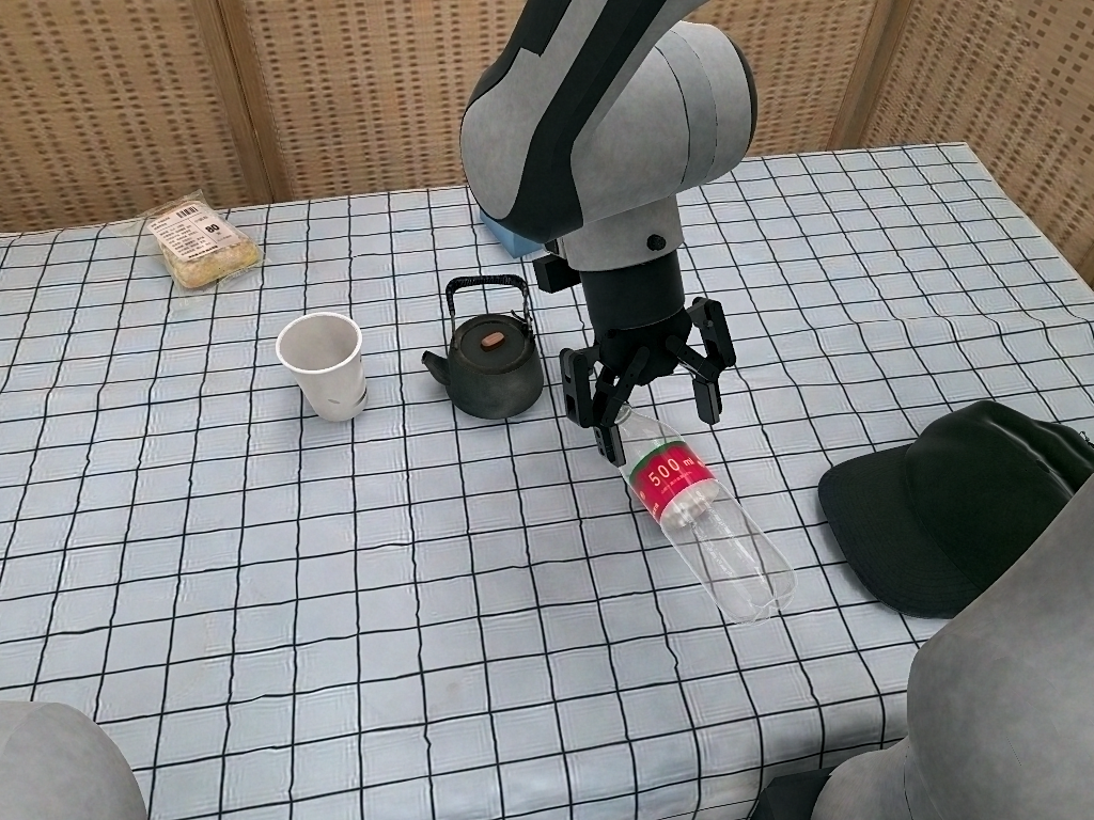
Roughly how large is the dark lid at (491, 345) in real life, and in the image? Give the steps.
Actual span ≈ 6.0 cm
Opposite edges: (460, 345), (524, 345)
Apparent span = 524 − 460 = 64 px
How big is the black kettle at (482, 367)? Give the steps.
Actual span ≈ 14.0 cm
Opposite edges: (466, 276), (491, 419)
Apparent span = √((491 − 466)² + (419 − 276)²) = 145 px
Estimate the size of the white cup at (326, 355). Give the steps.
Actual span ≈ 10.3 cm
Opposite edges: (300, 317), (364, 408)
Apparent span = √((364 − 300)² + (408 − 317)²) = 111 px
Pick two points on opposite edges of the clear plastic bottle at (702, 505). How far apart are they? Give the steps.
Actual span ≈ 6.3 cm
Opposite edges: (665, 536), (726, 487)
Apparent span = √((726 − 665)² + (536 − 487)²) = 78 px
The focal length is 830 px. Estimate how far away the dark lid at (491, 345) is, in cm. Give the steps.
Depth = focal length × actual span / apparent span = 830 × 6.0 / 64 = 77.8 cm
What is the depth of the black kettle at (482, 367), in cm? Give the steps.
Depth = focal length × actual span / apparent span = 830 × 14.0 / 145 = 80.1 cm
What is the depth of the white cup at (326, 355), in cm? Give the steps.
Depth = focal length × actual span / apparent span = 830 × 10.3 / 111 = 77.0 cm
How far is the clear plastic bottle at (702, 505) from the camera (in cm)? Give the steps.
Depth = focal length × actual span / apparent span = 830 × 6.3 / 78 = 67.0 cm
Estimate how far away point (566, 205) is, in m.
0.454
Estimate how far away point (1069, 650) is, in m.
0.230
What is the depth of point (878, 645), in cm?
64.4
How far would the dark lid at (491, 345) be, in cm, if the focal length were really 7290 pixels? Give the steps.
Depth = focal length × actual span / apparent span = 7290 × 6.0 / 64 = 683.4 cm
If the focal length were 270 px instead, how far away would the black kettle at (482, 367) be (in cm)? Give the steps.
Depth = focal length × actual span / apparent span = 270 × 14.0 / 145 = 26.1 cm
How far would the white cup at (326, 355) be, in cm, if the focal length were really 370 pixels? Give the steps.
Depth = focal length × actual span / apparent span = 370 × 10.3 / 111 = 34.3 cm
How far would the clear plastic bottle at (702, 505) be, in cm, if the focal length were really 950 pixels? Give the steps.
Depth = focal length × actual span / apparent span = 950 × 6.3 / 78 = 76.7 cm
